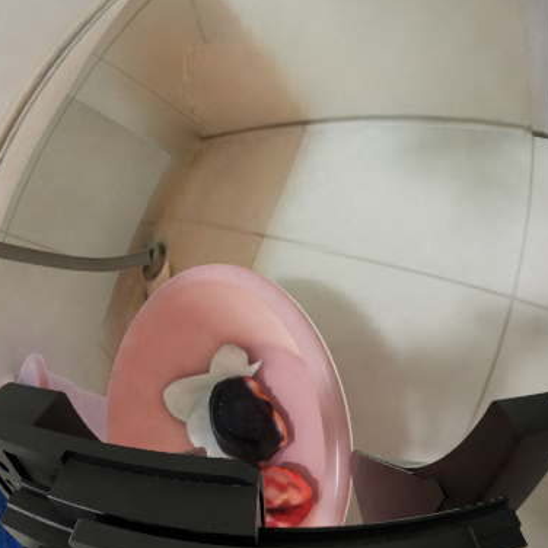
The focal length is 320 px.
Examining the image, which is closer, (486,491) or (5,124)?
(486,491)

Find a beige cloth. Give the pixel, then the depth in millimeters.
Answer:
[226,366], 339 millimeters

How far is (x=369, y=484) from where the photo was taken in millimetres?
105

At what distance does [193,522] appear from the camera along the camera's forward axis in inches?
1.09

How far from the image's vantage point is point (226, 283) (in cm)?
26.0

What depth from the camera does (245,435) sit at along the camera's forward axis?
10.86 inches

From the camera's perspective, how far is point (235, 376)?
1.101 ft

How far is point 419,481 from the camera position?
0.221ft

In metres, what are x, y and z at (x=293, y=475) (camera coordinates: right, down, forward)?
(0.017, 0.188, 0.253)

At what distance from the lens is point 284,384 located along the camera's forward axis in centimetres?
32.2

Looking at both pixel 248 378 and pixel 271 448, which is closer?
pixel 271 448

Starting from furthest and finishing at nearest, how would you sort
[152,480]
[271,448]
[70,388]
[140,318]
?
[70,388] → [140,318] → [271,448] → [152,480]

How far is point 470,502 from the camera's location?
0.149 feet

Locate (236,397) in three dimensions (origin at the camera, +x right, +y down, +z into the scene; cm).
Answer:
(-3.9, 12.5, 30.4)

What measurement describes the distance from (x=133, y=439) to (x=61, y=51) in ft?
1.302

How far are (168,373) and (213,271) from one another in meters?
0.172

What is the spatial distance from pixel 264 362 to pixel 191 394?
10.0cm

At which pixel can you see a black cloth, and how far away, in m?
(265,433), 0.276 m

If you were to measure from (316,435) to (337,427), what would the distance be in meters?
0.142
